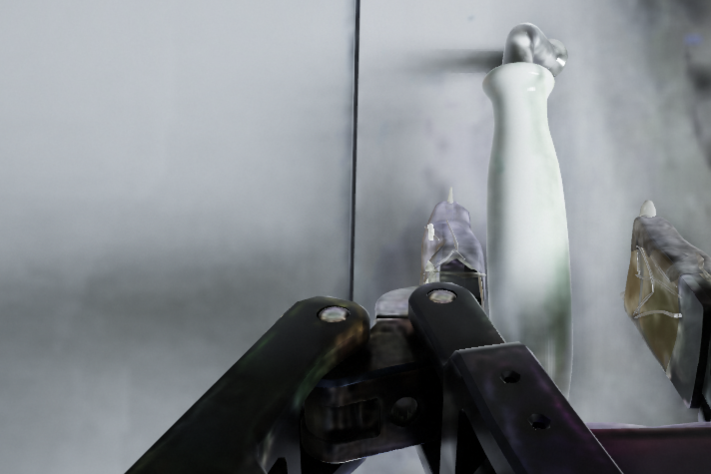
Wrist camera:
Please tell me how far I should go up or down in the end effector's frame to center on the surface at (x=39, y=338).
Shift 0.086 m down.

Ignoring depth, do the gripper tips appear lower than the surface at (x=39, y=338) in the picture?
No.

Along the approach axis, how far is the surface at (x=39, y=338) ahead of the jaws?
0.107 m along the approach axis.

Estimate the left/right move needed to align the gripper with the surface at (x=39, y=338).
0.187 m left or so.

